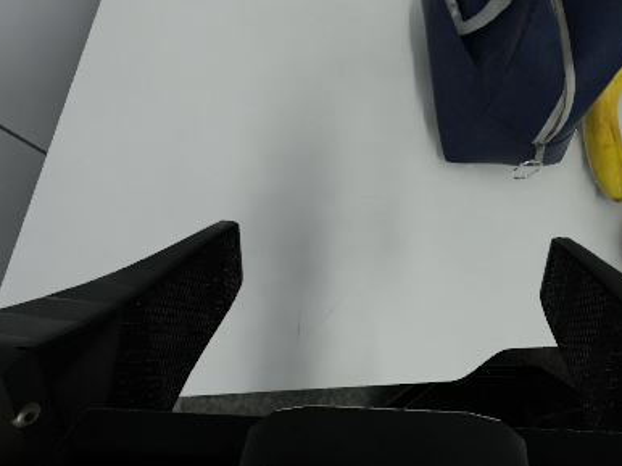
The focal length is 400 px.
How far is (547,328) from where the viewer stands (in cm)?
36.3

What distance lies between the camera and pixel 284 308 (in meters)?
0.405

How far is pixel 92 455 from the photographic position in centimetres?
6.5

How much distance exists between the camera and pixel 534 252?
0.380 metres

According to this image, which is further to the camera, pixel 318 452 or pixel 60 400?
pixel 60 400

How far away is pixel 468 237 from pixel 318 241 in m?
0.152

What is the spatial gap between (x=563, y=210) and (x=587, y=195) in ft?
0.119

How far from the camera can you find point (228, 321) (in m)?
0.410

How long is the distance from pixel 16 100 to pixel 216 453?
1.842 feet

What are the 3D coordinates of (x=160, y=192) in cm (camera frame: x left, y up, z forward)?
(13.3, 4.9, 45.0)

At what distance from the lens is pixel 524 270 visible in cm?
37.7

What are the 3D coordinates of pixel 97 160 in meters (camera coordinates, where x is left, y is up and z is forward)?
(0.197, 0.083, 0.467)

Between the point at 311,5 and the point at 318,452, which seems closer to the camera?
the point at 318,452

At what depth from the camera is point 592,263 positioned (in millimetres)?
91

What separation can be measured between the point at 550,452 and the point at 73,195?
1.577 ft

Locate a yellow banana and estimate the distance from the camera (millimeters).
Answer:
[603, 171], 360 millimeters

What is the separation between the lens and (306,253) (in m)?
0.414
